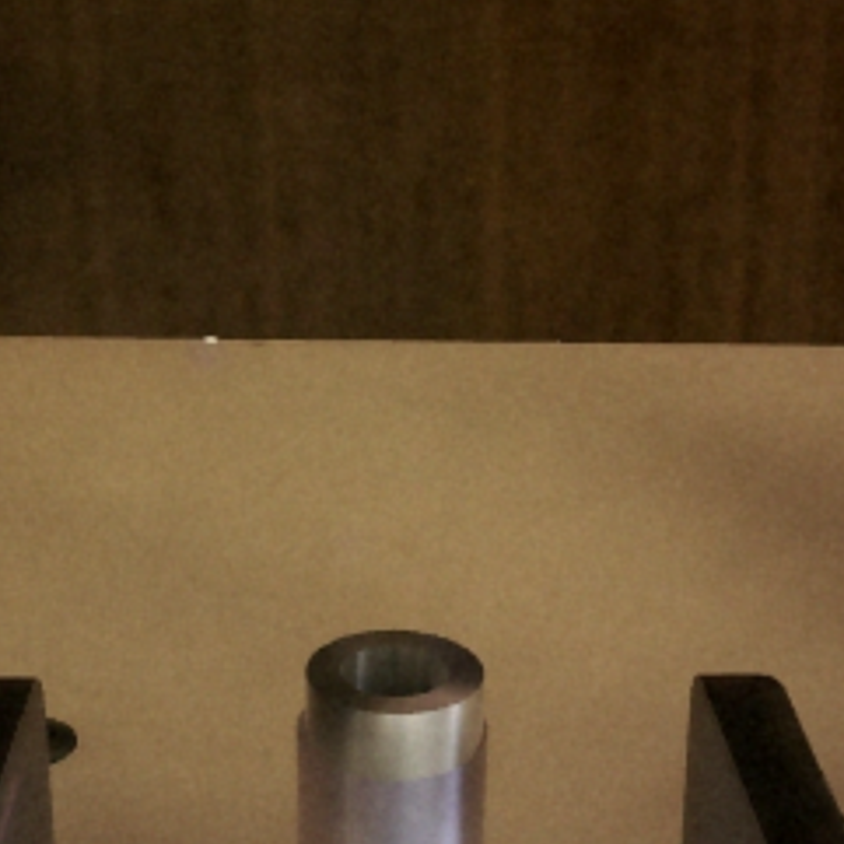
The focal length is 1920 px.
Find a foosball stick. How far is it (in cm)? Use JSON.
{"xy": [372, 828], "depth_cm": 15.3}
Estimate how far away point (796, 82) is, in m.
0.953
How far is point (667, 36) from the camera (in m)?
0.946
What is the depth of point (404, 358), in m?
0.404
